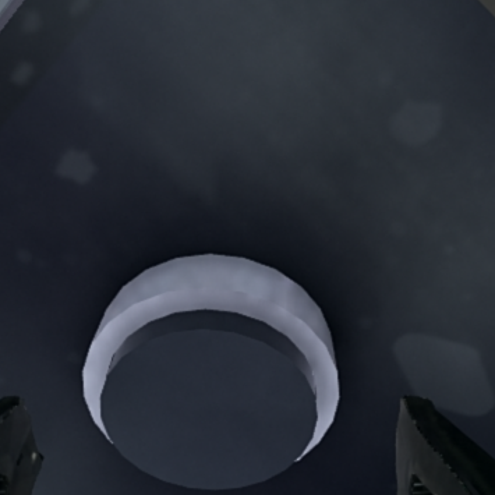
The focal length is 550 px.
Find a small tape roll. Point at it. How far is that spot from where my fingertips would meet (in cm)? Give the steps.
Where the fingertips would meet: at (214, 422), depth: about 10.6 cm
Small tape roll: at (180, 400), depth: about 10.5 cm
Forward = object depth - fingertip depth = 10.5 - 10.6 = -0.1 cm
Right of the fingertips: about -0.6 cm
Down from the fingertips: about -0.4 cm
Straight-line distance = sqrt(forward^2 + right^2 + down^2) = sqrt((-0.1)^2 + (-0.6)^2 + (-0.4)^2) = 0.7 cm
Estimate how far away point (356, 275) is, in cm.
11.3
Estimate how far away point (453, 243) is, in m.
0.109
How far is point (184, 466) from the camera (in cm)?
11.5
